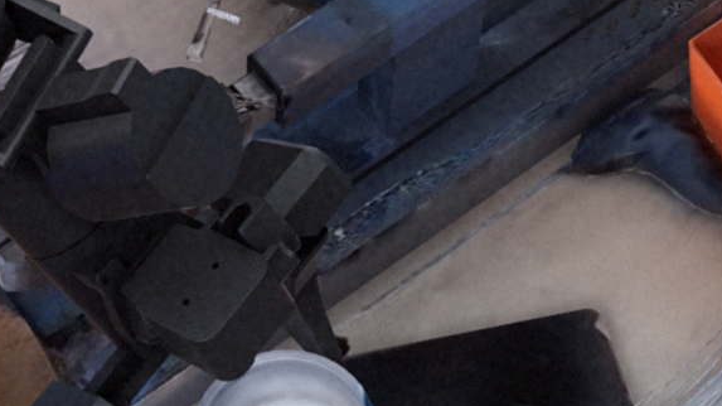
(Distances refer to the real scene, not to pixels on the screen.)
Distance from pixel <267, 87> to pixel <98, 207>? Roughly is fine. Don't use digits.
Twenty-five centimetres.

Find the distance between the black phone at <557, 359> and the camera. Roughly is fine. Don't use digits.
One hundred fifty-four centimetres.

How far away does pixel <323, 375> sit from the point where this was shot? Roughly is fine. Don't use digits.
One hundred thirty-six centimetres.

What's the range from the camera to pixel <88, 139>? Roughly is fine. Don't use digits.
One hundred twenty centimetres.

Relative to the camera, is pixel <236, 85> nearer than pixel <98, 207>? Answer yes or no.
No.

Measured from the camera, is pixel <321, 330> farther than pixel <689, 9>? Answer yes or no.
No.

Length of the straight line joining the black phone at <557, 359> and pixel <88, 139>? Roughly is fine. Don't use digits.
Forty-one centimetres.

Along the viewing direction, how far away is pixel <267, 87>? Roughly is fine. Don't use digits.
One hundred forty-five centimetres.

